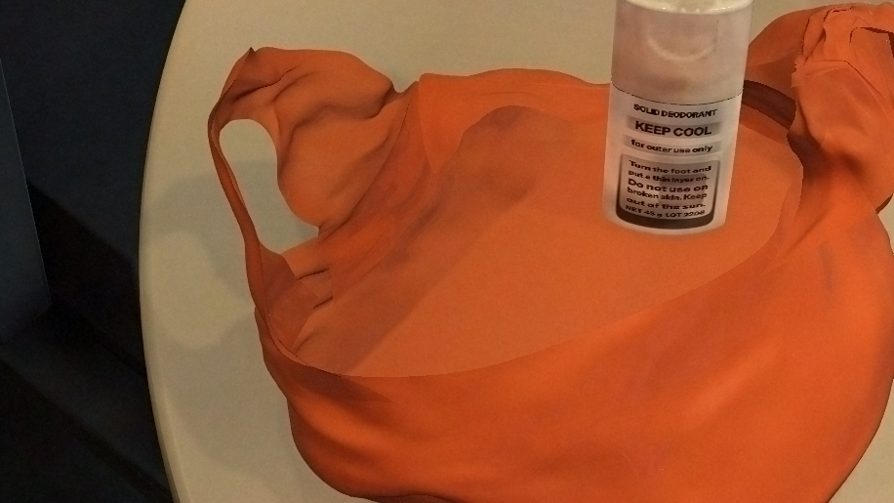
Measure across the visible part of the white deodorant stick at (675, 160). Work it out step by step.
Physical span ≈ 4.5 cm
Edges: (605, 153), (732, 166)
Span in the image = sqrt((732 - 605)^2 + (166 - 153)^2) = 128 px
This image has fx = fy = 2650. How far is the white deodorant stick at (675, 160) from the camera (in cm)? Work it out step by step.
Distance from the camera = focal length * physical span / span in the image = 2650 * 4.5 / 128 = 93.2 cm
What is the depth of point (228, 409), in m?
0.903
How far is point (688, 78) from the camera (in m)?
0.880
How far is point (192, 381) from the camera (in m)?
0.911
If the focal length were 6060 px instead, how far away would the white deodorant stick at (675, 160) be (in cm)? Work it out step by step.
Distance from the camera = focal length * physical span / span in the image = 6060 * 4.5 / 128 = 213.0 cm
